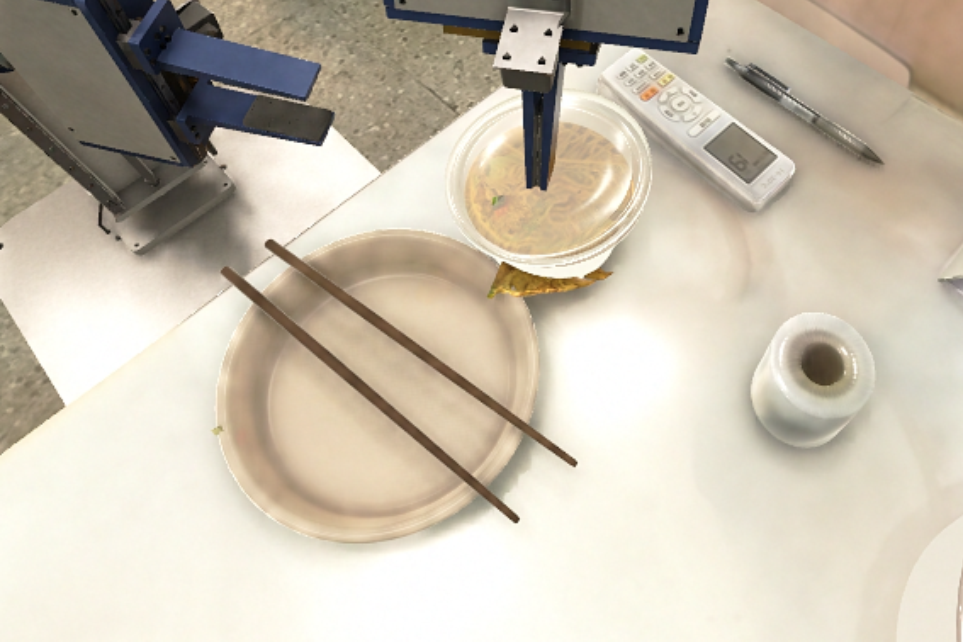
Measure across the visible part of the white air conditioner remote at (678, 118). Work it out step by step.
Actual size ≈ 15.9 cm
Edges: (609, 66), (777, 192)
Size in pixels = √((777 − 609)² + (192 − 66)²) = 210 px
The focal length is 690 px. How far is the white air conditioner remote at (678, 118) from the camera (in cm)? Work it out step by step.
Distance = focal length × actual size ÷ size in pixels = 690 × 15.9 ÷ 210 = 52.2 cm
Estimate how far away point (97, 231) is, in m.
1.027
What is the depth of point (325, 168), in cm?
106.8
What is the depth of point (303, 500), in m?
0.394
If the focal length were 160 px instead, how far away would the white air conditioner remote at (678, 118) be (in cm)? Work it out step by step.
Distance = focal length × actual size ÷ size in pixels = 160 × 15.9 ÷ 210 = 12.1 cm
